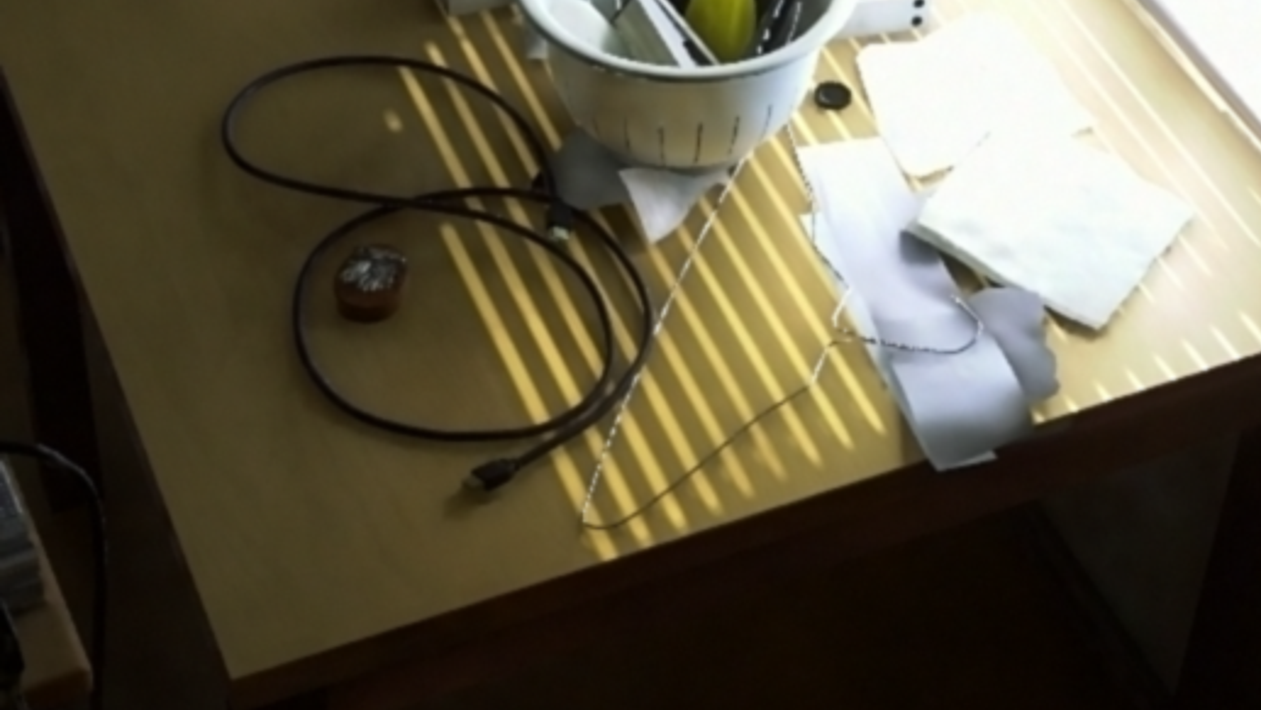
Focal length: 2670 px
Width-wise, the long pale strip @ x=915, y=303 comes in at 0.08 metres.
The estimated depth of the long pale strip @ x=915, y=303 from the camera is 1.99 metres.
